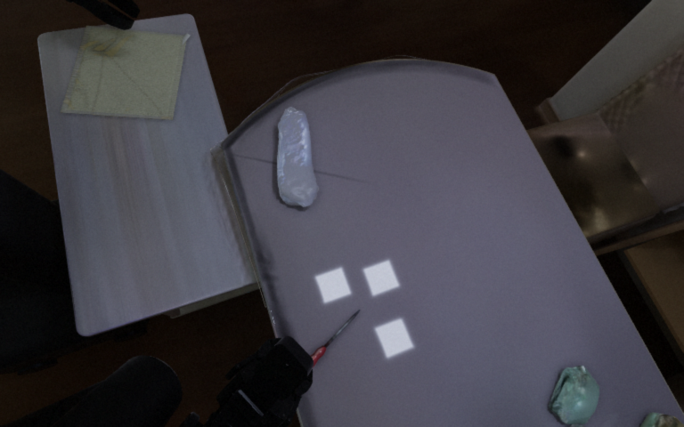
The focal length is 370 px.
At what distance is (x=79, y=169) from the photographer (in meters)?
0.83

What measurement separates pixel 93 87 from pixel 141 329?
2.545 feet

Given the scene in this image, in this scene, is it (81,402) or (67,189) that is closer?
(81,402)

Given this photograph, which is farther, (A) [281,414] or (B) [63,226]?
(B) [63,226]

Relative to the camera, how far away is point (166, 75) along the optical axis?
0.94 metres

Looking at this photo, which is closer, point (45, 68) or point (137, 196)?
point (137, 196)

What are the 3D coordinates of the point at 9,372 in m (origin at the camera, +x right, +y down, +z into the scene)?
(-1.004, 0.480, 1.116)

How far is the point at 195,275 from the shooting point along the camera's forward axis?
0.79m

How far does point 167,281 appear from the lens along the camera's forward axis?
77.6 cm

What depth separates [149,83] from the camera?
0.93m

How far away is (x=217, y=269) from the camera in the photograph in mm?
799

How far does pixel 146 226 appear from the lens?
810 mm

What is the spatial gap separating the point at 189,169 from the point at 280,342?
60.2cm

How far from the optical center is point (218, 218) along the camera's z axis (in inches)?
33.00

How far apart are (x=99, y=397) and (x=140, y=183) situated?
609 millimetres

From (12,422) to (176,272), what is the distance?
1.358 feet

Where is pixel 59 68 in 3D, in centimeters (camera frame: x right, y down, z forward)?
(-69.8, -36.0, 91.3)
